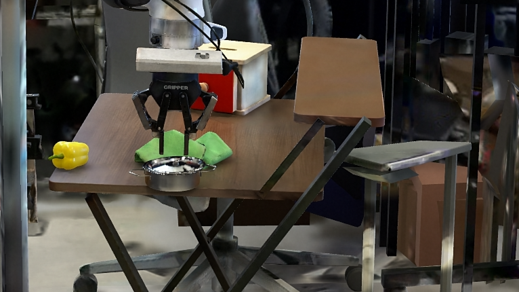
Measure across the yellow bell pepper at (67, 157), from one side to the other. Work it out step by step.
Actual size ≈ 4.6 cm
Edges: (67, 169), (69, 142)
Size in pixels = sqrt((69 - 67)^2 + (169 - 142)^2) = 27 px
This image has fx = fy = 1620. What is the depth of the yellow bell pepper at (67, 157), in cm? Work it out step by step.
Distance from the camera = focal length * actual size / size in pixels = 1620 * 4.6 / 27 = 276.0 cm
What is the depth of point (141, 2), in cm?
255.1
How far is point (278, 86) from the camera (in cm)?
385.0
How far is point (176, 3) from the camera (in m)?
2.54
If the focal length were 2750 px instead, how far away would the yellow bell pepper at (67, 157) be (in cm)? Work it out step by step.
Distance from the camera = focal length * actual size / size in pixels = 2750 * 4.6 / 27 = 468.5 cm
